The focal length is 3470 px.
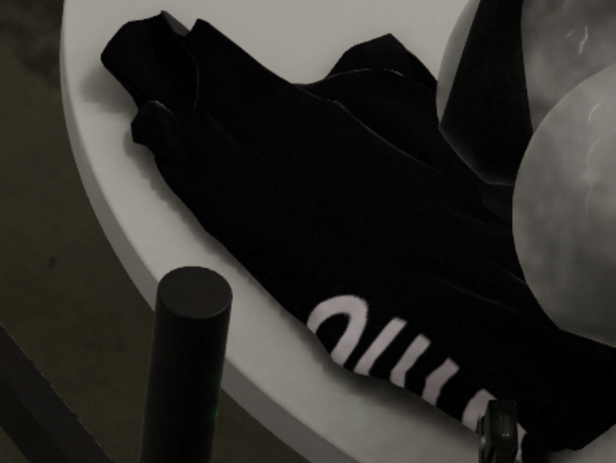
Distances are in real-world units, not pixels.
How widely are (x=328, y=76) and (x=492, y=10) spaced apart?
48.0cm

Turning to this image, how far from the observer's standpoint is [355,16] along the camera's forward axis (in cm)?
212.7

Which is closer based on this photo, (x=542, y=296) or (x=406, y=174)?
(x=542, y=296)

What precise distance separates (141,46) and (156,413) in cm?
77.4

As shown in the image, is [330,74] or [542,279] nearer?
[542,279]

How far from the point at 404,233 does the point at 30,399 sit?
0.559m

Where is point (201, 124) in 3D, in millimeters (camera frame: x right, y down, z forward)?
(-62, -62, 2009)

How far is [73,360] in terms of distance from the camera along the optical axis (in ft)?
9.412

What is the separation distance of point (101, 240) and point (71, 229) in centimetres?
2.8

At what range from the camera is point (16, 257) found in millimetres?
2949

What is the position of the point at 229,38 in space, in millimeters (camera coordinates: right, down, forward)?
(-48, -117, 2101)

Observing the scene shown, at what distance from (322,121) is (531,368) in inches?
8.15

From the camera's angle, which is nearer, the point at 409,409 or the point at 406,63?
the point at 409,409

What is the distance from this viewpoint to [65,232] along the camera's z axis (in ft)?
9.769

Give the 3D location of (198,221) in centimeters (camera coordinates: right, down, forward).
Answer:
(-6.3, -0.6, 198.3)

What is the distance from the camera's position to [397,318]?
189.8cm

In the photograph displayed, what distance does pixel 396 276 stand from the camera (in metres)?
1.929

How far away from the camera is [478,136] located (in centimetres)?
161.8

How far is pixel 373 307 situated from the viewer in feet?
6.268

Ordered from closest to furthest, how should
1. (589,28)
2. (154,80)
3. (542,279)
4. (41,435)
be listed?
(542,279) → (41,435) → (589,28) → (154,80)

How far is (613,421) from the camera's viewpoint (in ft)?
6.231

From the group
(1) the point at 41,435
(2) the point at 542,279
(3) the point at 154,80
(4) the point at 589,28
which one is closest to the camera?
(2) the point at 542,279

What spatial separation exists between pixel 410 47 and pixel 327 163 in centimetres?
16.6
